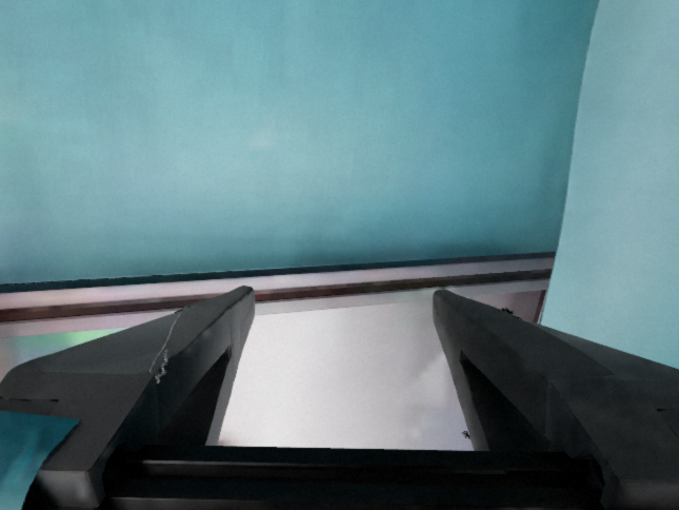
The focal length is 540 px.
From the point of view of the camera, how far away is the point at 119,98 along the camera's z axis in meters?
0.202

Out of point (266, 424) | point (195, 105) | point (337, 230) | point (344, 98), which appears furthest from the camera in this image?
point (266, 424)

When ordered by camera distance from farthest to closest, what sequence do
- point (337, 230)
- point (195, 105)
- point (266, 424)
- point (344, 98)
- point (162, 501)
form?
point (266, 424), point (337, 230), point (344, 98), point (195, 105), point (162, 501)

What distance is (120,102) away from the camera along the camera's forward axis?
0.666 feet

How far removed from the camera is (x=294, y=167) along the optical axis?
239 mm

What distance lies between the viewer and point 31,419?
7.9cm

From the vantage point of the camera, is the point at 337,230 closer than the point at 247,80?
No

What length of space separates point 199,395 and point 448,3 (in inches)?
7.61

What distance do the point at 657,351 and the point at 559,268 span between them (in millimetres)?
61

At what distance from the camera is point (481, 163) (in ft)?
0.901

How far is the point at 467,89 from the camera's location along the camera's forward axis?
255mm

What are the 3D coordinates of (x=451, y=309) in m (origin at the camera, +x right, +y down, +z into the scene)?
(0.029, 0.014, 0.145)

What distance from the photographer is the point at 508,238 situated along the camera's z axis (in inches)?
11.51

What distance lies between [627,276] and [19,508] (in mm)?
284

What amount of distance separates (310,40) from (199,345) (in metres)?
0.153

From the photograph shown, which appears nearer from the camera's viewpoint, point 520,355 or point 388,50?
point 520,355

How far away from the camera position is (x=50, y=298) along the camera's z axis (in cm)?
20.5

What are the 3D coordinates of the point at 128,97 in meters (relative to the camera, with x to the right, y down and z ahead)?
(-0.080, -0.060, 0.203)

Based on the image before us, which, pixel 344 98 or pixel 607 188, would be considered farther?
pixel 607 188

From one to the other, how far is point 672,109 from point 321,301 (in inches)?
7.27

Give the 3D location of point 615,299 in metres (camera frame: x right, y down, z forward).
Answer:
(0.142, 0.023, 0.288)

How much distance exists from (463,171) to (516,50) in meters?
0.060

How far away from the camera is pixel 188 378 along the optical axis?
0.105 metres
